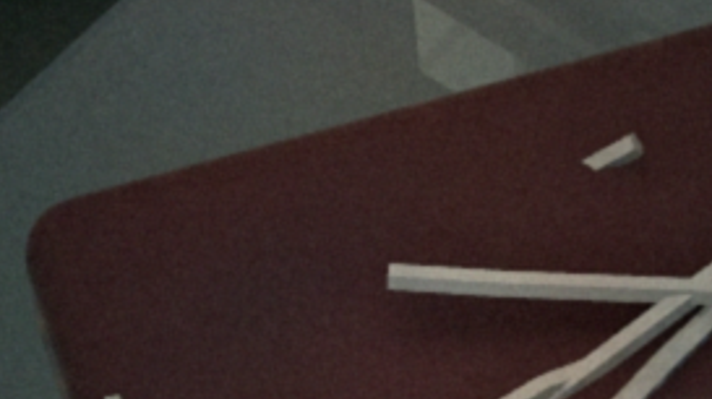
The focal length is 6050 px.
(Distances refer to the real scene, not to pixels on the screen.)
Quick check: how far is the spot at (x=369, y=382) from the spot at (x=687, y=337)? Use a full sentence.
The estimated distance from the spot at (x=687, y=337) to the spot at (x=369, y=382) is 4.3 cm.
I want to know how far the spot at (x=687, y=337) is from the camera. Use a full sentence.
The camera sees the spot at (x=687, y=337) at a depth of 79.9 cm.
How far off is the spot at (x=369, y=382) from whoever took this picture? Use a full sentence.
The spot at (x=369, y=382) appears at a camera distance of 80.1 cm.
